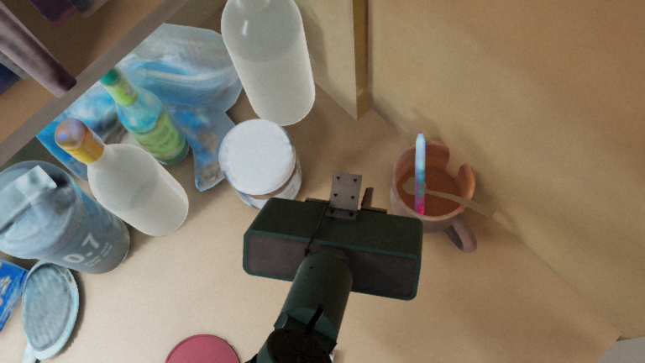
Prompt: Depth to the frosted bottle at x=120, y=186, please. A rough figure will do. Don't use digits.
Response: Sixty-nine centimetres

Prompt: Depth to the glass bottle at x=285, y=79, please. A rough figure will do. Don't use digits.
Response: Seventy-five centimetres

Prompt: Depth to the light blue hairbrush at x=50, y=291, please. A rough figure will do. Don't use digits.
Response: Eighty-one centimetres

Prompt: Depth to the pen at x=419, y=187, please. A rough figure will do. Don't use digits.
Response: Seventy-nine centimetres

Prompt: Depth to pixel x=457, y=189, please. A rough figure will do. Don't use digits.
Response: Eighty-four centimetres

